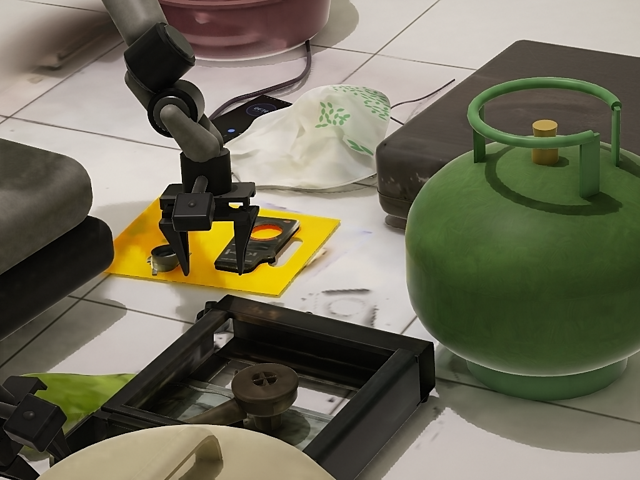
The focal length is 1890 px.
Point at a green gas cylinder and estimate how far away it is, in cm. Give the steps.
Location: (553, 300)
Endpoints: (522, 78), (522, 398)
Apparent size = 398 - 78 = 320 px
Actual size: about 34.4 cm
Distance = focal length * actual size / apparent size = 1890 * 34.4 / 320 = 203.2 cm
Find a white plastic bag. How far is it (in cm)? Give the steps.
Location: (275, 152)
Endpoints: (306, 92), (306, 188)
Apparent size = 188 - 92 = 96 px
Actual size: about 12.9 cm
Distance = focal length * actual size / apparent size = 1890 * 12.9 / 96 = 254.0 cm
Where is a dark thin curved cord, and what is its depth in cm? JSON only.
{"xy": [245, 97], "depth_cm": 277.4}
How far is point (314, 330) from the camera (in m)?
2.05
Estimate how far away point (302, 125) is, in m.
2.53
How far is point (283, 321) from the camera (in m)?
2.07
